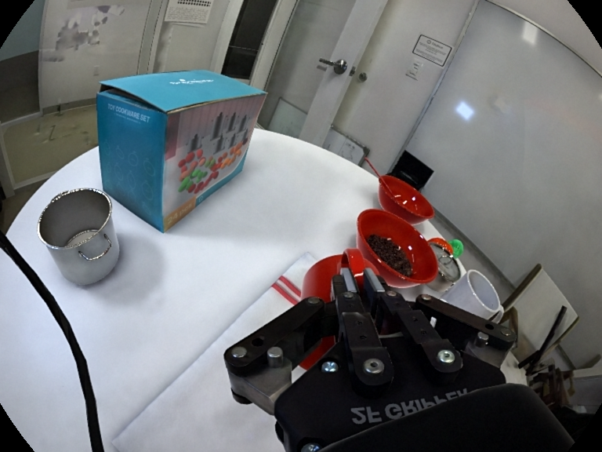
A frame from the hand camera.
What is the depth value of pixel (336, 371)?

0.070 m.

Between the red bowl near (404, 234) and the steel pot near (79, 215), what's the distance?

0.522 m.

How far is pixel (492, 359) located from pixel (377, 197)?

0.553 m.

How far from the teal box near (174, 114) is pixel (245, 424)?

0.297 m.

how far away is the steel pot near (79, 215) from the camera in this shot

0.214 m.

